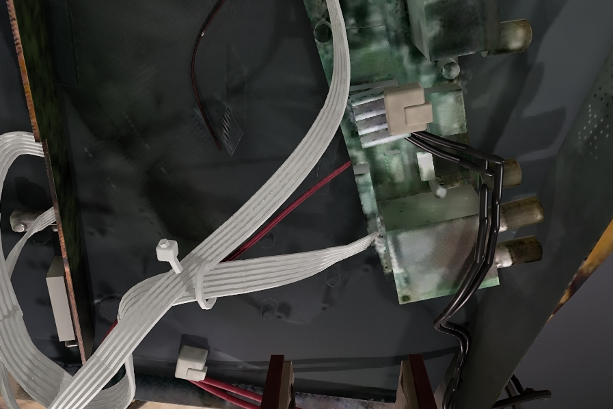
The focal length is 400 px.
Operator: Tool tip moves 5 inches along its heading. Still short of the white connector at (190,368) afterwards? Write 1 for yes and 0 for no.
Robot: 0
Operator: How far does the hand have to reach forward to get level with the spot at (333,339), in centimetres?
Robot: about 6.0 centimetres
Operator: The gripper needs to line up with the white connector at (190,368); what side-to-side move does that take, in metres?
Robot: 0.071 metres to the left
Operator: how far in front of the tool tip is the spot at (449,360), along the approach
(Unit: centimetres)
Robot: about 5.9 centimetres
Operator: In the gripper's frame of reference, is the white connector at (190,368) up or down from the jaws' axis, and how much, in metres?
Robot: 0.068 metres down
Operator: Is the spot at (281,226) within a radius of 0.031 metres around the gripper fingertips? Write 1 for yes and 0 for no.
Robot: 0
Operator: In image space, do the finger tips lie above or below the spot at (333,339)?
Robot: below
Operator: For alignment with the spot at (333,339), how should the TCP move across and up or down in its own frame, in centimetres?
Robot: 0.3 centimetres to the left, then 5.8 centimetres down
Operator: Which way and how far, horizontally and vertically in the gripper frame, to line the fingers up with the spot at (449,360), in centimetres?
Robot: 5.5 centimetres to the right, then 7.2 centimetres down
